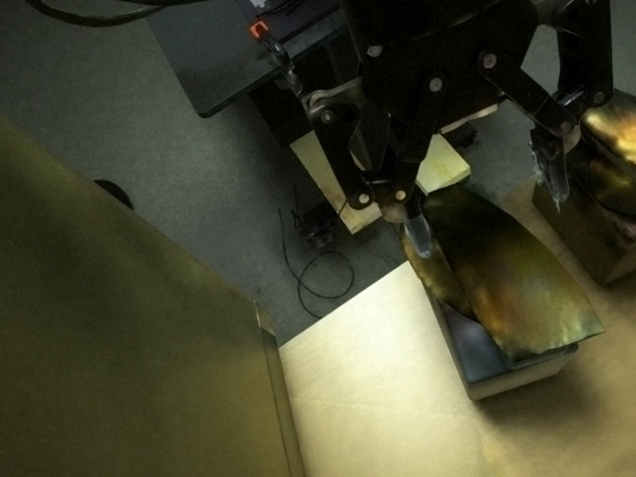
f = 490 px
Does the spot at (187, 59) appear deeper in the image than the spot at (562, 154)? yes
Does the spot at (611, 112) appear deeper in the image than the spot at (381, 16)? yes
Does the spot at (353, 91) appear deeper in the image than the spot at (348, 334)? no
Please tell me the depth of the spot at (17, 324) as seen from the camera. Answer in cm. 17.0
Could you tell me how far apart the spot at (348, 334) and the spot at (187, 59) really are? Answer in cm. 68.7
